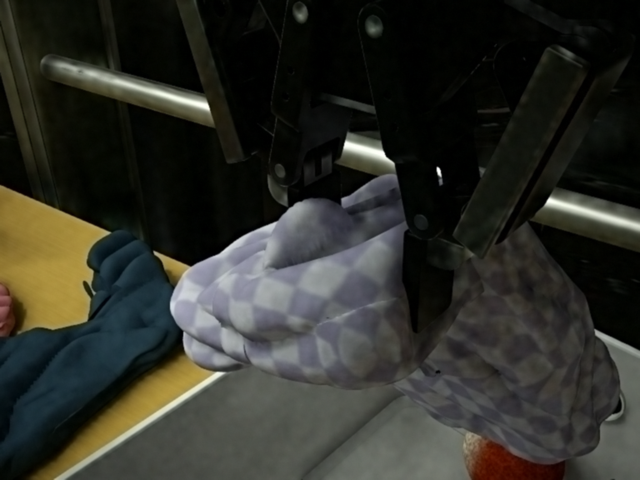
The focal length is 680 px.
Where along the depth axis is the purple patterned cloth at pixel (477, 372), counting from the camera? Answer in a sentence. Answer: The depth is 301 millimeters.
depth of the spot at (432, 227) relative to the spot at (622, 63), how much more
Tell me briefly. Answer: By about 34 millimeters.
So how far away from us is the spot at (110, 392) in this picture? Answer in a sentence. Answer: Its depth is about 638 millimeters.
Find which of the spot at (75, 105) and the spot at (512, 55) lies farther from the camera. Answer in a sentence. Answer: The spot at (75, 105) is more distant.
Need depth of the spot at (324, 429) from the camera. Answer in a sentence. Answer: The camera is 567 millimeters from the spot at (324, 429).
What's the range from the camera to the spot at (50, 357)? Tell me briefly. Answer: 635 millimeters, roughly.
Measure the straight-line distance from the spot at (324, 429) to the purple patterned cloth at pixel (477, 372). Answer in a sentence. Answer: I'd say 292 millimeters.
